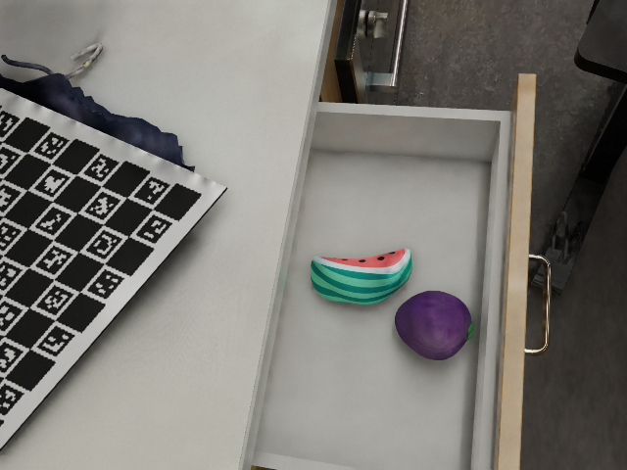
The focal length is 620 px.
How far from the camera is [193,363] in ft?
1.829

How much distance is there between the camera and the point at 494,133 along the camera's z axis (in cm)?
69.9

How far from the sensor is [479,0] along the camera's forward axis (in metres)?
1.729

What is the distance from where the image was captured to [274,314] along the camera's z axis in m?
0.575

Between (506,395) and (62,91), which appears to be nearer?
(506,395)

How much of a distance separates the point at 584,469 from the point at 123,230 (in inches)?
43.51

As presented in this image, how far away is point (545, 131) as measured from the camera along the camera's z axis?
1.548 metres

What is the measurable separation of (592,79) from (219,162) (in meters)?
1.286

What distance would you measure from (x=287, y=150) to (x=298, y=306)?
0.200 m

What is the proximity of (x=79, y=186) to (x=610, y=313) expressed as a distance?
1189 millimetres

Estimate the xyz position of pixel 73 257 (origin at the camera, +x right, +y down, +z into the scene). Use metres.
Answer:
(-0.220, 0.020, 0.569)

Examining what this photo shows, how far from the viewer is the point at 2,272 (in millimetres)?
569

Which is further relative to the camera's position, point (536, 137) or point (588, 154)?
point (536, 137)

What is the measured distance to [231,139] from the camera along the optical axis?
64.0cm

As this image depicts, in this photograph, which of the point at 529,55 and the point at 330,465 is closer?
the point at 330,465

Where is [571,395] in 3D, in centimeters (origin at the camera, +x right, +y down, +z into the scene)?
(54.6, 33.9, 131.2)

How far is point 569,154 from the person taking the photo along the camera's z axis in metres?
1.516
